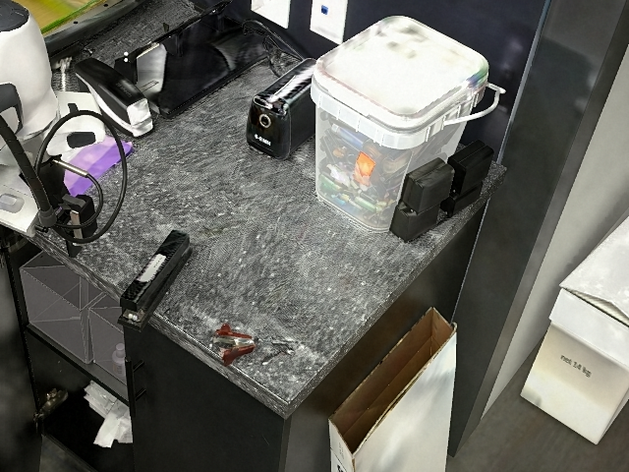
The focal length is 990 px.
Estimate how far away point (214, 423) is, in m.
1.514
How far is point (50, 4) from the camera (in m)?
1.794
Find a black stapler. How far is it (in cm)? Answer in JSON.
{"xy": [170, 251], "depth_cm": 142.0}
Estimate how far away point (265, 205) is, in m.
1.565
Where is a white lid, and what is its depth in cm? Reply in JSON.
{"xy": [361, 74], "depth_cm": 142.6}
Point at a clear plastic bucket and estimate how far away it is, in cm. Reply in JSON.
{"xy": [383, 183], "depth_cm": 145.5}
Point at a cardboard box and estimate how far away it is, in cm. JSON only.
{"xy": [363, 433], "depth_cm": 170.9}
